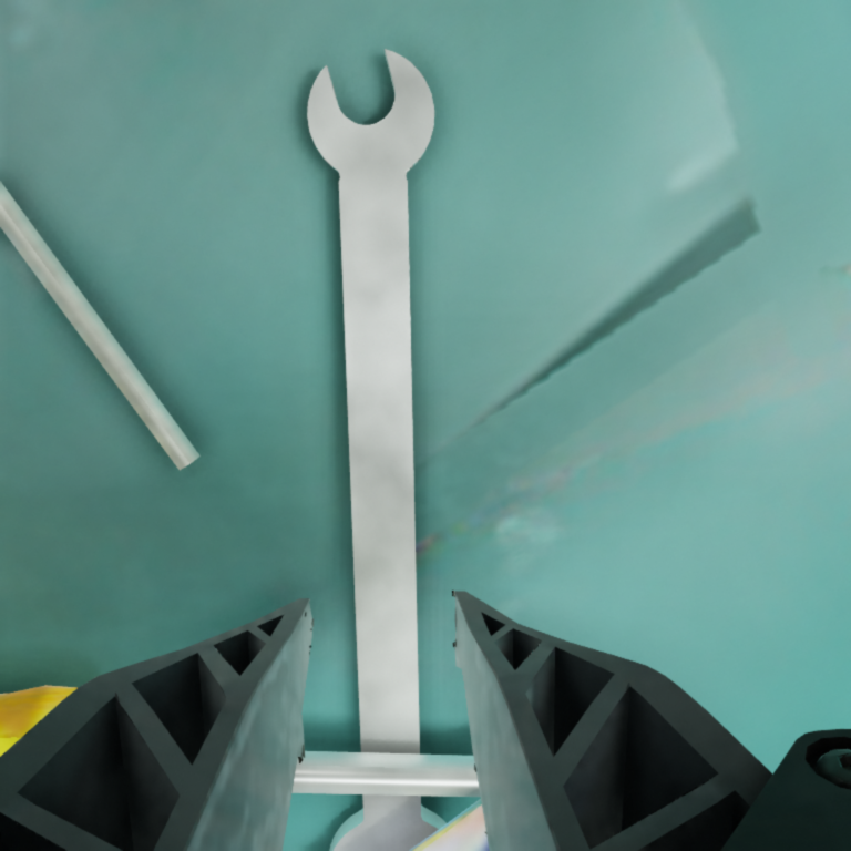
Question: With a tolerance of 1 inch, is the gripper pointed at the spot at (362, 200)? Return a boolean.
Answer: False

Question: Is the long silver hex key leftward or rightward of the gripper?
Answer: Left.

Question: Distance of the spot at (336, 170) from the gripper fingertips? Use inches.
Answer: 3 inches.

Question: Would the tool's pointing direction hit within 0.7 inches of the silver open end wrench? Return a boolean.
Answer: True

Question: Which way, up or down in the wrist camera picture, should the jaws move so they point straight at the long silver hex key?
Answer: Up.

